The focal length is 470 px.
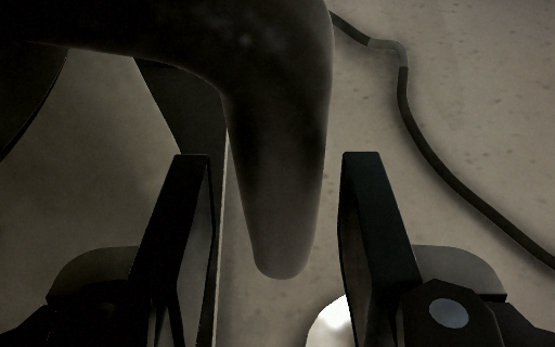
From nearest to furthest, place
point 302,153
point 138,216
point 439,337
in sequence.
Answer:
point 439,337, point 302,153, point 138,216

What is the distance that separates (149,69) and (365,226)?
20.2 cm

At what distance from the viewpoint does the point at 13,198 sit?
75 mm

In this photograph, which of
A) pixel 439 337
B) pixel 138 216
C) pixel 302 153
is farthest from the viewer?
pixel 138 216

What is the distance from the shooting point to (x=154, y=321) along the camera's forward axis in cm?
5.9

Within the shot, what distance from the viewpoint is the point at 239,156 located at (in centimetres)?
8.5

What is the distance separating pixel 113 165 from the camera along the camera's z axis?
0.10 meters

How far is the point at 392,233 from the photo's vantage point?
0.07 meters

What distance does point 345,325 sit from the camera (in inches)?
9.07

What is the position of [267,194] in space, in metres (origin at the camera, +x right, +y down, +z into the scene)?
(-0.002, 0.004, 0.094)

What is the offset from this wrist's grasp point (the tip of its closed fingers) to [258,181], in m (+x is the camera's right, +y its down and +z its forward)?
(-0.004, -0.003, -0.011)

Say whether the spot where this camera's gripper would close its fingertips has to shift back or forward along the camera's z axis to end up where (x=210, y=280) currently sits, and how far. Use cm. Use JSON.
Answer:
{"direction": "forward", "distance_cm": 10.0}

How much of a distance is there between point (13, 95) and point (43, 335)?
0.110 feet

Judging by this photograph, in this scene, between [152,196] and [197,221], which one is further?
[152,196]

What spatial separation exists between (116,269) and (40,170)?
23 mm

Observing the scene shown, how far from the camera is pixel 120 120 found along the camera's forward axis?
10.3 cm

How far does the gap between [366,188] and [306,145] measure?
14mm

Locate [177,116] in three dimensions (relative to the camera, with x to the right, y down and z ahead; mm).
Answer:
(-50, -29, 236)

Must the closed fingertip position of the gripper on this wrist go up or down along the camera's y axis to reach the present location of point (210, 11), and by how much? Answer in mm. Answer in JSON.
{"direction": "up", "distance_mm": 23}

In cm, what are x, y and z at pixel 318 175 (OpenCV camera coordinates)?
(0.8, 0.0, 9.4)

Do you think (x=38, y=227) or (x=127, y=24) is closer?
(x=127, y=24)

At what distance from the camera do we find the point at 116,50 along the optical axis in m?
0.06

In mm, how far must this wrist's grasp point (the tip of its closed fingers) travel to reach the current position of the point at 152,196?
41

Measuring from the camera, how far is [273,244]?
0.392ft

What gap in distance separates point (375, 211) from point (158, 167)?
7.3cm

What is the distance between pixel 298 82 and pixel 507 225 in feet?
0.76

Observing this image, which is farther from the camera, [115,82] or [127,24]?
[115,82]
